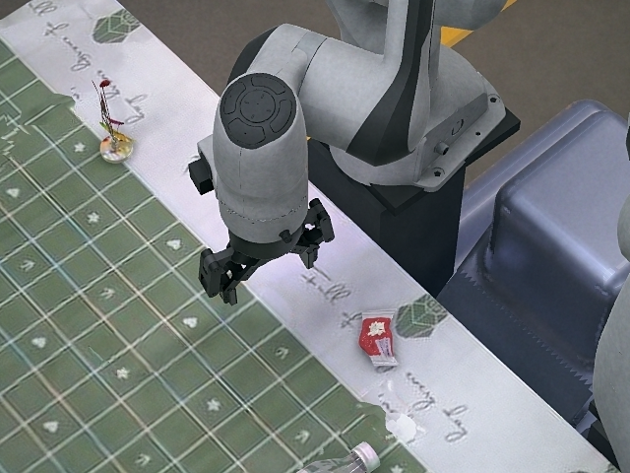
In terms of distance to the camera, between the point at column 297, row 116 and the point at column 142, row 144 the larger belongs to the point at column 142, row 144.
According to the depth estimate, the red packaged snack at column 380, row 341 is 180 centimeters from the camera.
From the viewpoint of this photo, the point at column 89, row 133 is 198 centimeters away.
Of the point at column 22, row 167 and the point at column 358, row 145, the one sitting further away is the point at column 22, row 167.
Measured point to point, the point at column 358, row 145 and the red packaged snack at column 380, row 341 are 39 centimeters apart.
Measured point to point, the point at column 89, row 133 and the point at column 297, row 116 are 62 centimeters apart.
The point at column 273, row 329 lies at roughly 182 centimeters from the camera.
